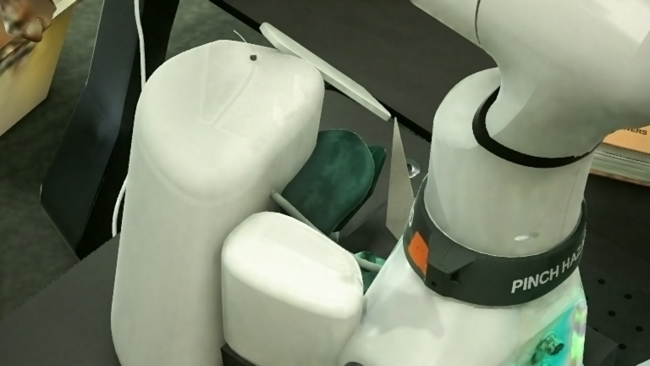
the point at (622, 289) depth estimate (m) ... 1.44
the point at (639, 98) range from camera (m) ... 1.04
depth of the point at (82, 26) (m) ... 2.97
